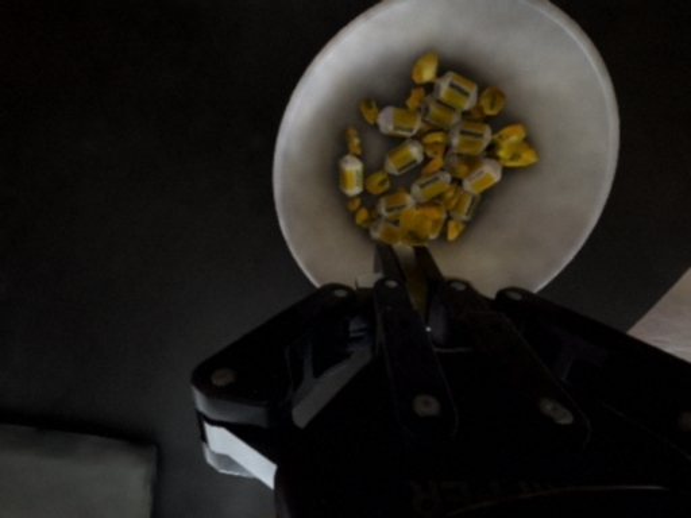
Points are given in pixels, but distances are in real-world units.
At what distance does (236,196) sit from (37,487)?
1.176 feet

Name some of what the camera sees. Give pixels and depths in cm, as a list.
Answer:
- sweet (478, 176): 21.3 cm

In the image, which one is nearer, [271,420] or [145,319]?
[271,420]

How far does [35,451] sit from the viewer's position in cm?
32.1

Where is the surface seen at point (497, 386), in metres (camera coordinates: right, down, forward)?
(0.035, 0.029, 0.081)

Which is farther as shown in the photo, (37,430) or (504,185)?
(37,430)

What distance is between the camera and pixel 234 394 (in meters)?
0.075

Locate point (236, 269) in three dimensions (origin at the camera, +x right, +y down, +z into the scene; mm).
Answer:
(-83, 8, 269)

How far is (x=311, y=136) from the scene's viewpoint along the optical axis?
185mm

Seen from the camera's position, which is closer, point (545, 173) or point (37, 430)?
point (545, 173)

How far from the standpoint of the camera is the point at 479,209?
0.238 metres

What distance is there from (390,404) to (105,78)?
24.6cm

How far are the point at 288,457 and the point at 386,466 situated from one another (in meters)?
0.018

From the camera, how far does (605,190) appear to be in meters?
0.167

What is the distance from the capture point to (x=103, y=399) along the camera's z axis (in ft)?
1.076

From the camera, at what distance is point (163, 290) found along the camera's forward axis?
0.276 metres

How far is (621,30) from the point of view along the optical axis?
0.205 metres

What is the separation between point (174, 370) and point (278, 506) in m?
0.294
